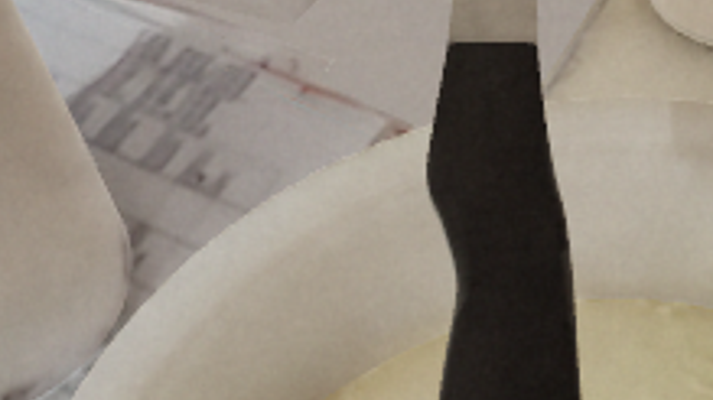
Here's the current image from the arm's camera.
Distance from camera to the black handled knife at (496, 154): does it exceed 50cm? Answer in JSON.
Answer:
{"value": false}
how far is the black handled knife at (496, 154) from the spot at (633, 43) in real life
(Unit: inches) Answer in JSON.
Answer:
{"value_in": 11.6}
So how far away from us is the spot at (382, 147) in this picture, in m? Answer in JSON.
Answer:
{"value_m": 0.364}
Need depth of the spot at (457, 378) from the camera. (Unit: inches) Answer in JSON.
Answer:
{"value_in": 9.4}
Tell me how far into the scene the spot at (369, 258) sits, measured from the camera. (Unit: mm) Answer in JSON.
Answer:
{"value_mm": 371}
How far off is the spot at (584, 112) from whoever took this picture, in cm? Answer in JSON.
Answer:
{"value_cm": 36.2}
